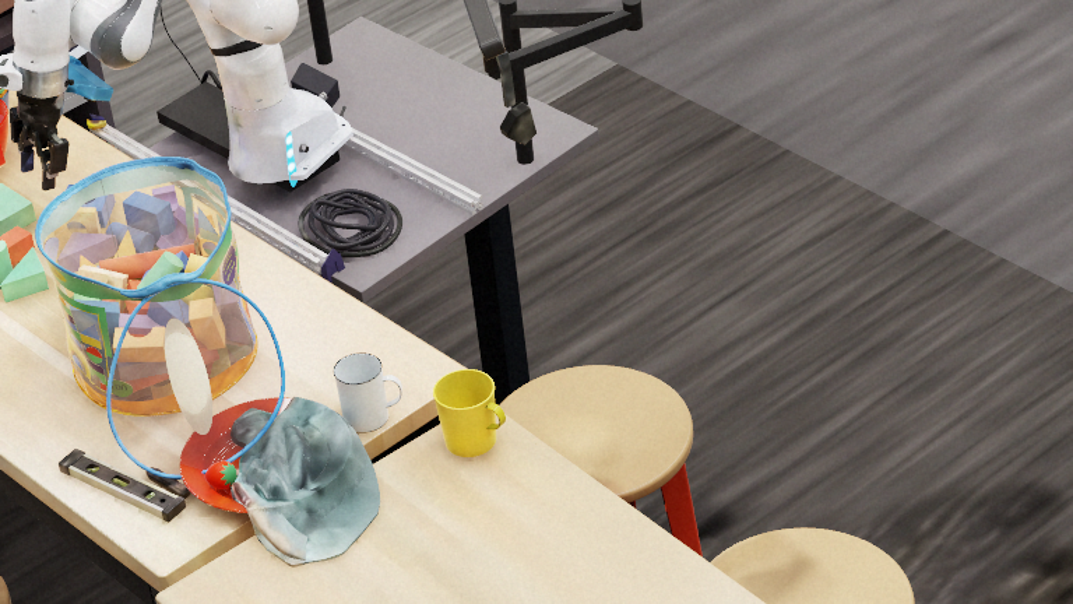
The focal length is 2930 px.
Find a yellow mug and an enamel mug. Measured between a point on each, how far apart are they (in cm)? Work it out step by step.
Yellow mug: at (471, 399), depth ≈ 433.1 cm
Enamel mug: at (370, 394), depth ≈ 432.7 cm
Offset across the image ≈ 14.9 cm
Depth offset = 433.1 - 432.7 = 0.4 cm
Distance = sqrt(offset across the image^2 + depth offset^2) = sqrt(14.9^2 + 0.4^2) = 14.9 cm
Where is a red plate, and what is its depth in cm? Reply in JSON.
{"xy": [196, 485], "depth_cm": 426.9}
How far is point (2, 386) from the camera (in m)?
4.54
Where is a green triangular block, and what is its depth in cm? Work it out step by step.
Position in the image: (25, 273)
Edge pixels: (4, 280), (42, 267)
Size in pixels = sqrt((42 - 4)^2 + (280 - 267)^2) = 40 px
Physical size ≈ 6.4 cm
Depth = focal length * physical size / size in pixels = 2930 * 6.4 / 40 = 468.8 cm
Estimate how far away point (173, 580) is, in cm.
418.2
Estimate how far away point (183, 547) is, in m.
4.21
